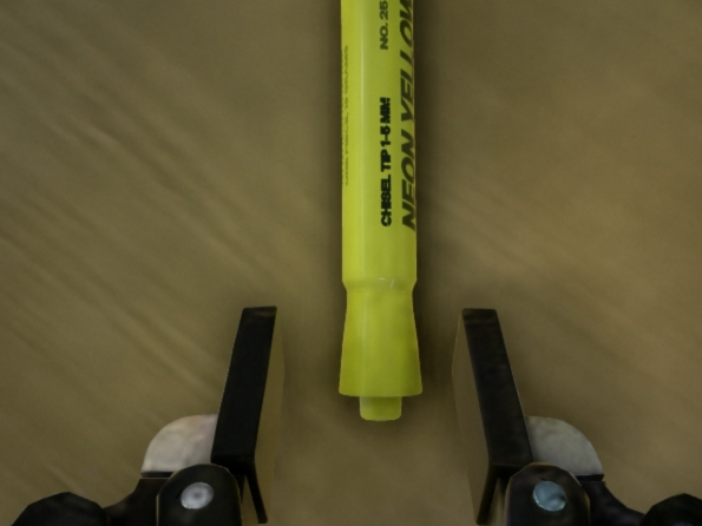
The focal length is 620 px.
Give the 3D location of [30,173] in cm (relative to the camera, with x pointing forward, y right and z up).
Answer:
(15.7, -8.0, 2.2)

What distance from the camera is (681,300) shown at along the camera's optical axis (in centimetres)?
15.1

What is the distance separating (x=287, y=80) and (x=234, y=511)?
10.6 cm

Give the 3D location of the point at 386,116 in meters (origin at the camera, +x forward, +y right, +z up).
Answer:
(0.138, 0.008, 0.032)

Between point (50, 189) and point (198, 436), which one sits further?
point (50, 189)

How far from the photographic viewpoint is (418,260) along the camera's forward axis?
153 millimetres

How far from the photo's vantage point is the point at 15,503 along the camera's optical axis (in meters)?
0.150

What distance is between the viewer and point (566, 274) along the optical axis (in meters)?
0.152

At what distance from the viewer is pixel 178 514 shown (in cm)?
9.0

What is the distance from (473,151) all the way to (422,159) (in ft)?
0.042

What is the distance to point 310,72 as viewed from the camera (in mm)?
158

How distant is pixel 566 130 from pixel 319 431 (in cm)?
9.6

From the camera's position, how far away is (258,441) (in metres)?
0.106

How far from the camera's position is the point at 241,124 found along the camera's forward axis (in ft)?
0.514

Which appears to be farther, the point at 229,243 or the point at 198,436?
the point at 229,243

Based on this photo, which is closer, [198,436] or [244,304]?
[198,436]

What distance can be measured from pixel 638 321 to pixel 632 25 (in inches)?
2.94
